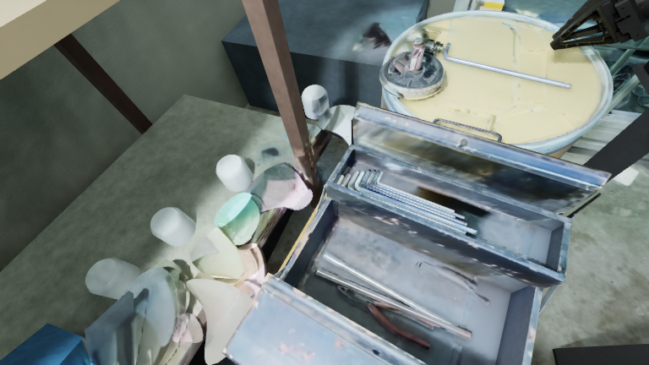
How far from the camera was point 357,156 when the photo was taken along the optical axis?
1.808 feet

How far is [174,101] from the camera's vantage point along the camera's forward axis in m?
1.05

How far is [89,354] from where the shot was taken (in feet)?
1.55

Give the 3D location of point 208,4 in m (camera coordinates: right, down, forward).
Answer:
(-0.442, -0.677, 1.075)

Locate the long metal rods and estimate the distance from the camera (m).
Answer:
[430,313], 0.492 m

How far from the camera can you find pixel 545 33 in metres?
0.60

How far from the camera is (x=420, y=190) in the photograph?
20.14 inches

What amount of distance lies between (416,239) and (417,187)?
0.313ft

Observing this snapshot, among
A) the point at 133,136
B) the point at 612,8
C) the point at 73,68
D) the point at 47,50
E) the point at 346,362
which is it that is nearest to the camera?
the point at 346,362

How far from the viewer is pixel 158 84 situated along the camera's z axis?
97.6cm

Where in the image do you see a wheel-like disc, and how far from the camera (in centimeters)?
(419, 70), 52.7 centimeters

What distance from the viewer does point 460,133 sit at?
16.66 inches

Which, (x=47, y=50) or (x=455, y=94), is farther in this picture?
(x=47, y=50)

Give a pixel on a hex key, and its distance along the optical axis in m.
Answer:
(564,84), 0.507 m

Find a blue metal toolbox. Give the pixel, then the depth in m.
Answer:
[389,245], 0.573 m

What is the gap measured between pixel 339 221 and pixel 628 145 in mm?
629

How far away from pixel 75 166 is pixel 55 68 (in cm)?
26.4

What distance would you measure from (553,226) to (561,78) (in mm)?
290

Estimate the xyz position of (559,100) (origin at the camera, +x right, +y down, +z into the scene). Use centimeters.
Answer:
(41.5, -14.6, 50.0)

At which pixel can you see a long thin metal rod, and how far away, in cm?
[368,292], 51.3 cm

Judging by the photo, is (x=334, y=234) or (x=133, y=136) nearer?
(x=334, y=234)

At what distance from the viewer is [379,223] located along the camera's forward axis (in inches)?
21.51
